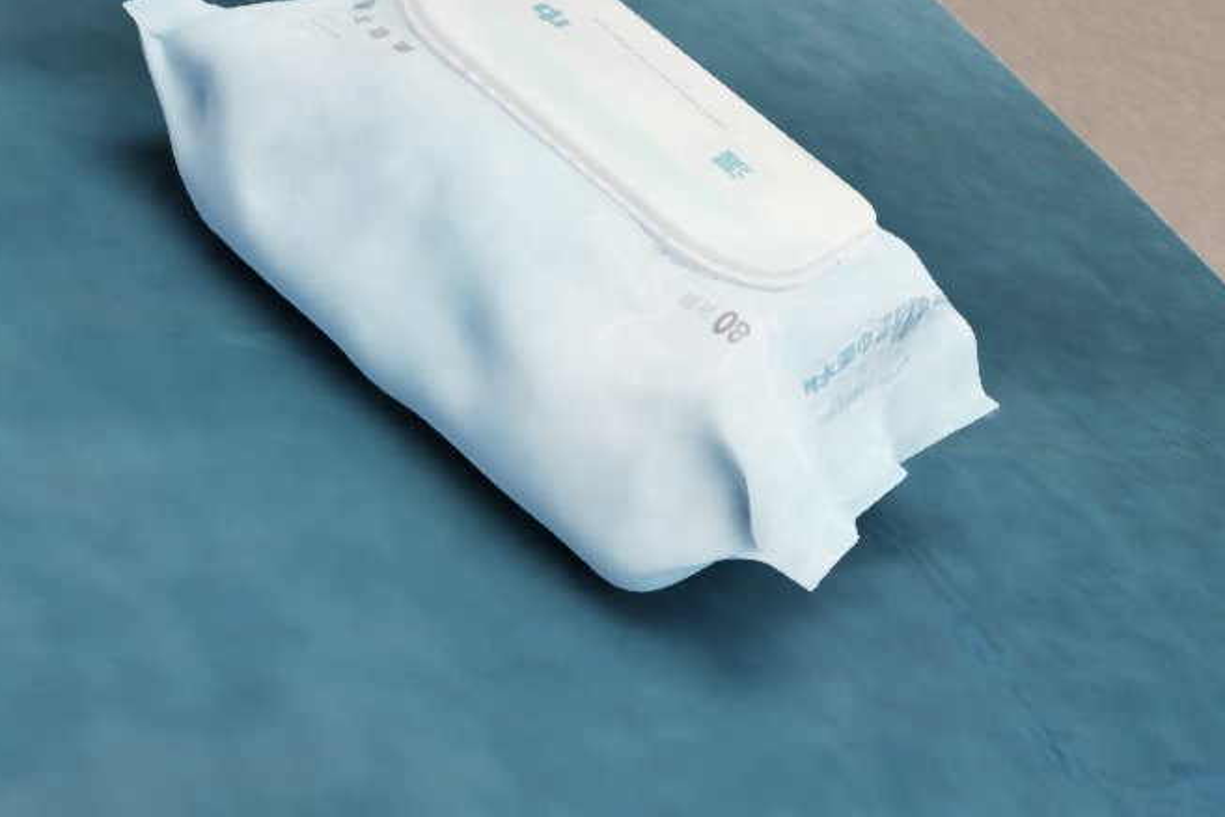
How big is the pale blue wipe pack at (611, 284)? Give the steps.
Physical size ≈ 17.0 cm
Edge pixels: (280, 1), (871, 505)
Size in the image = √((871 - 280)² + (505 - 1)²) = 777 px
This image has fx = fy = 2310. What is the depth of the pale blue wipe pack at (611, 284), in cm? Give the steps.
Distance from the camera = focal length × physical size / size in the image = 2310 × 17.0 / 777 = 50.5 cm
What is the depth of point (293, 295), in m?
0.50
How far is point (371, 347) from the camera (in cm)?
49.3
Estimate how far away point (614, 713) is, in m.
0.46
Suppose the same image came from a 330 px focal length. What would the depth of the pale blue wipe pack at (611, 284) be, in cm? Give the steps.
Distance from the camera = focal length × physical size / size in the image = 330 × 17.0 / 777 = 7.2 cm
